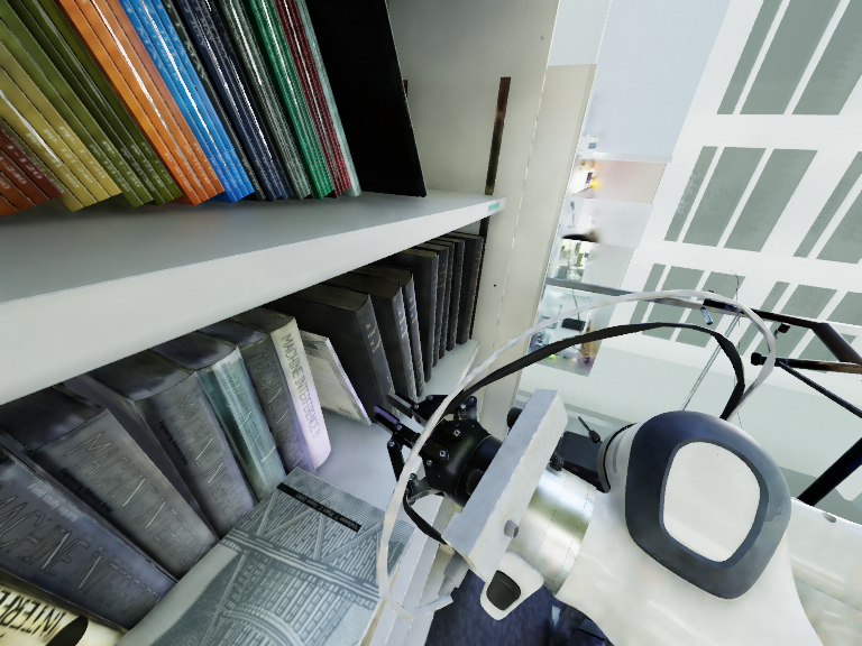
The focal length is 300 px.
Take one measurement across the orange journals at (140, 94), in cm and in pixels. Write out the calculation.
Physical size ≈ 2.9 cm
Edge pixels: (123, 104), (163, 81)
Size in the image = √((163 - 123)² + (104 - 81)²) = 46 px
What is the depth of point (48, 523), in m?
0.19
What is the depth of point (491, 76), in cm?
59.5
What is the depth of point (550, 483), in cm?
24.1
